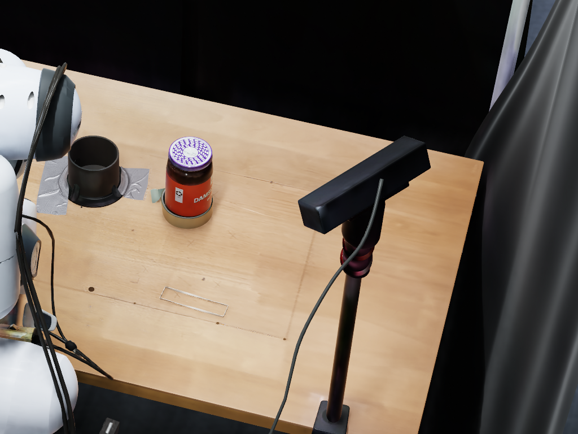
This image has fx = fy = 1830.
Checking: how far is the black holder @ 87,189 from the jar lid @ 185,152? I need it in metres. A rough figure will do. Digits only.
0.2
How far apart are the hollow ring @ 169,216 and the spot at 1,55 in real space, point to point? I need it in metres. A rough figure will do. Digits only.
0.7
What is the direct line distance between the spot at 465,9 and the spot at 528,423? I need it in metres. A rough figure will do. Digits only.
0.8
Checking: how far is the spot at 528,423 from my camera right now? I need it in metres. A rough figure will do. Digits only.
2.6
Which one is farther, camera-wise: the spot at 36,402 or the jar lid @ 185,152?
jar lid @ 185,152
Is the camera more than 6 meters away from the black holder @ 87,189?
no
